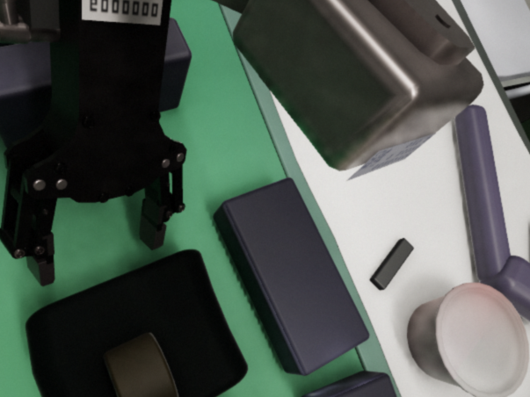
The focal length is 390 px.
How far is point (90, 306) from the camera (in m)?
0.225
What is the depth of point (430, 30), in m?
0.079
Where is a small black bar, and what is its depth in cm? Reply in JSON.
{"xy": [400, 257], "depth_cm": 33.5}
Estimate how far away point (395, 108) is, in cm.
7.4
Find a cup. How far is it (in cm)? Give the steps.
Position in the image: (478, 331)
Opposite edges: (451, 384), (493, 288)
Size in pixels = √((493 - 451)² + (384 - 288)²) = 105 px
True size ≈ 8.4 cm
Distance from the camera = focal length · true size / size in pixels = 390 · 8.4 / 105 = 31.2 cm
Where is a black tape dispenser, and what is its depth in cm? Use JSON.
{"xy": [94, 381], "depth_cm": 21.2}
